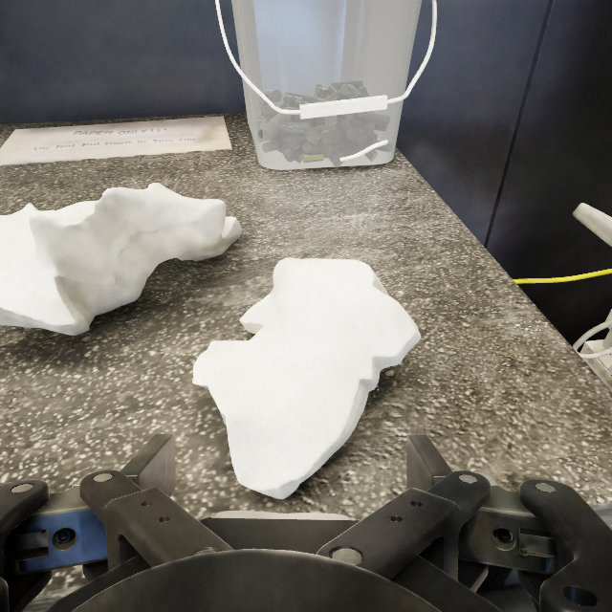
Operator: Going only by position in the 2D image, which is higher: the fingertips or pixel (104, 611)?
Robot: the fingertips
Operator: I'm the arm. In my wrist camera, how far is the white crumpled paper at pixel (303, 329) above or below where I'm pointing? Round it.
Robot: up: 0.04 metres
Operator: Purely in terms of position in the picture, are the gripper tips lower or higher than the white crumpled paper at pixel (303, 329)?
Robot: lower
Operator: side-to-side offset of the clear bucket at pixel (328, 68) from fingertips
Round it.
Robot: right: 0.03 metres
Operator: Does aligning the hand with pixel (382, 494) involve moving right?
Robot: yes
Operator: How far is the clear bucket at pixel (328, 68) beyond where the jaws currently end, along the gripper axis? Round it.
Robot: about 0.29 metres
